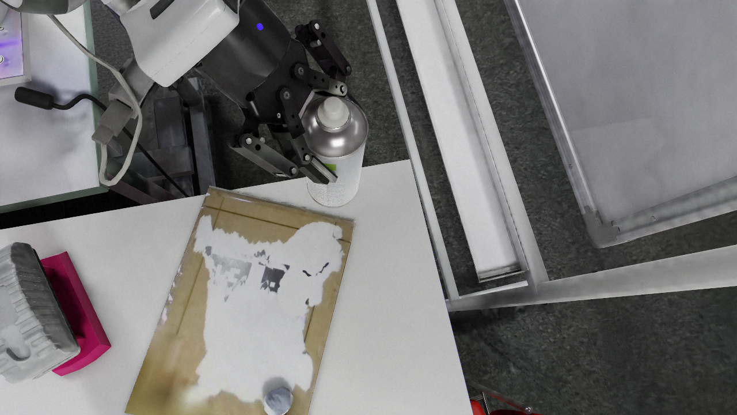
Pixel (731, 350) or pixel (244, 341), farther from camera?
pixel (731, 350)
Need depth of pixel (201, 177) from the camera. Answer in meters. Round it. Just the number.
1.2
Compare pixel (566, 304) with pixel (402, 34): which one is closer to the camera?
pixel (566, 304)
